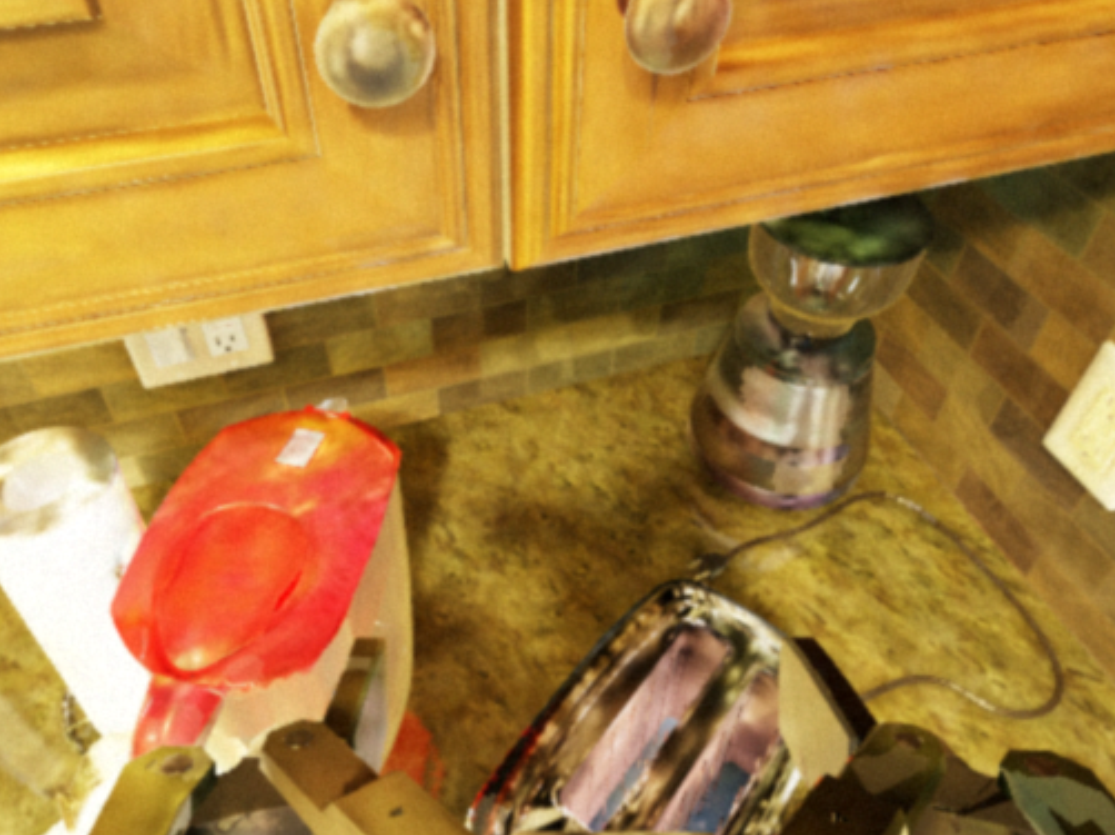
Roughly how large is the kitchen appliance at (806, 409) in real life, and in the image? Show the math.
Real size ≈ 16.3 cm
Opposite edges: (699, 382), (870, 426)
Size in pixels = √((870 − 699)² + (426 − 382)²) = 177 px
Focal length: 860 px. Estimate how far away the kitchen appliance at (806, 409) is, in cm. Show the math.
Depth = focal length × real size ÷ size in pixels = 860 × 16.3 ÷ 177 = 79.2 cm
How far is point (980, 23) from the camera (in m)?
0.287
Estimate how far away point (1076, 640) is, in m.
0.734
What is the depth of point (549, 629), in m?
0.742
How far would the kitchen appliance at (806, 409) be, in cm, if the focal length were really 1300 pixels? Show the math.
Depth = focal length × real size ÷ size in pixels = 1300 × 16.3 ÷ 177 = 119.7 cm
